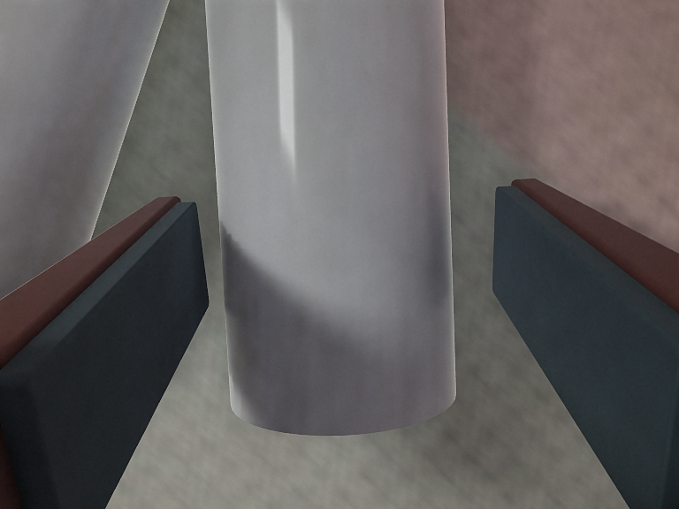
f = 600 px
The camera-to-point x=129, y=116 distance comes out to 113 mm.
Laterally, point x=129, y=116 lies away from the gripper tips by 41 mm left.
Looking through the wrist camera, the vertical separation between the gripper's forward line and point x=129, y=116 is 21 mm up.
